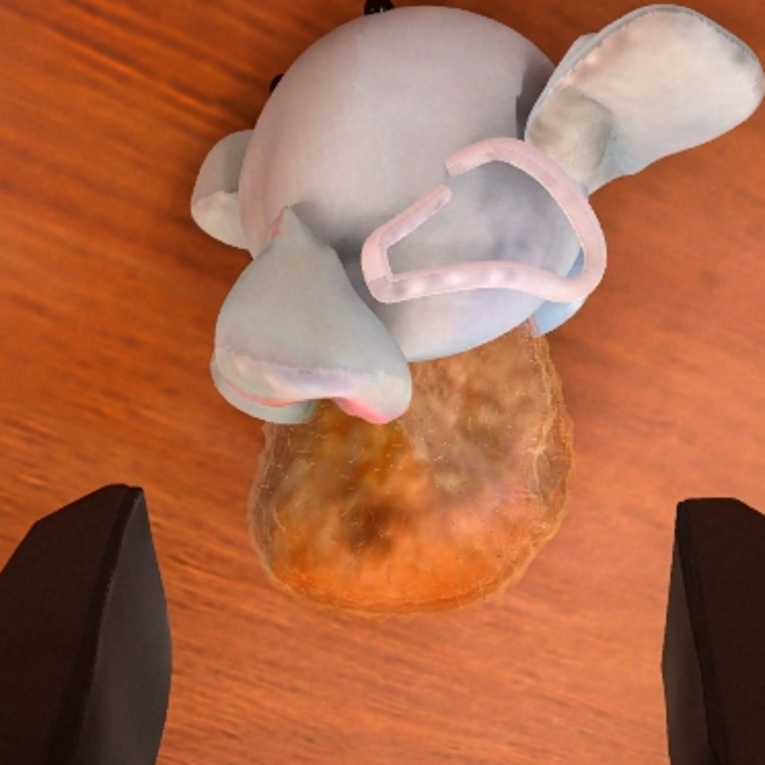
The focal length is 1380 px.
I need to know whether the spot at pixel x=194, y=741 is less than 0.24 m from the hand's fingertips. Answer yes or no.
yes
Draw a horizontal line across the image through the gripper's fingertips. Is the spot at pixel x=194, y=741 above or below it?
below
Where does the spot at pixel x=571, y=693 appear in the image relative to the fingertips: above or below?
below
